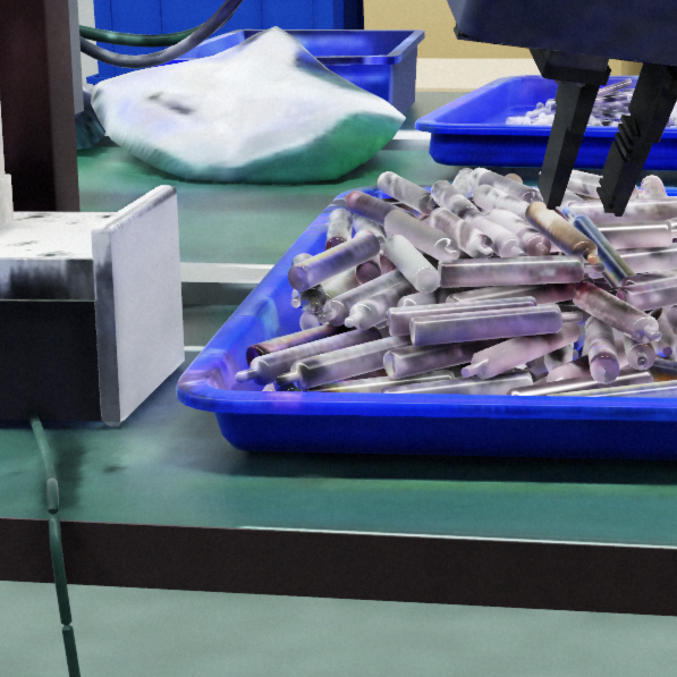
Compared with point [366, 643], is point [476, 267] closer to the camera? yep
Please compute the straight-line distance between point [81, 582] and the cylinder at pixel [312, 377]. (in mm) 112 millimetres
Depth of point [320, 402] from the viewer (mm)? 704 millimetres
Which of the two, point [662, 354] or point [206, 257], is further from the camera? point [206, 257]
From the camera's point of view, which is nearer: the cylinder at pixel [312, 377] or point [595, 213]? the cylinder at pixel [312, 377]
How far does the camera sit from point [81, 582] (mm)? 679 millimetres
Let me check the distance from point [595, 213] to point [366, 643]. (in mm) 1753 millimetres
